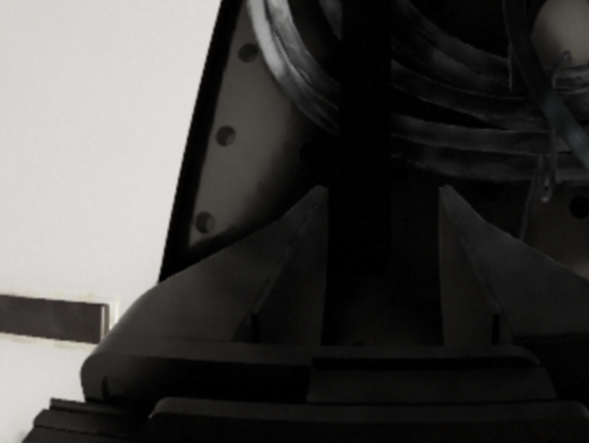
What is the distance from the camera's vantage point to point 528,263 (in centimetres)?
10.6

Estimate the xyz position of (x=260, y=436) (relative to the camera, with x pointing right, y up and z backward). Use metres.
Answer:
(-0.004, -0.024, -0.071)

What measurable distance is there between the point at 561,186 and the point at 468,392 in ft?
0.37

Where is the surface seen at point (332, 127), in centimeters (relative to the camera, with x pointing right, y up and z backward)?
(1.0, 2.4, -17.4)

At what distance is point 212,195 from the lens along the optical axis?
191 mm

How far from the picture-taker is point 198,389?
87 mm

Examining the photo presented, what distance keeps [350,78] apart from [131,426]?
105 mm

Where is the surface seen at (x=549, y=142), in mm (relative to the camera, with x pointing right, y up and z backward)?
(60, 18, -149)

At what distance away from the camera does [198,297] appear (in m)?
0.10

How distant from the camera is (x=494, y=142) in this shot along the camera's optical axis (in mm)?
153

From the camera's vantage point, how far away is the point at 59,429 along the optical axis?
8.0 cm

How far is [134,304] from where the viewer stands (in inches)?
3.93

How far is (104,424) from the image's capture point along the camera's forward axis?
81 millimetres

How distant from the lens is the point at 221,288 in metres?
0.10

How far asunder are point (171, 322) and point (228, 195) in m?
0.10

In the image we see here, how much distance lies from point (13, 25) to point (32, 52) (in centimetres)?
1.1
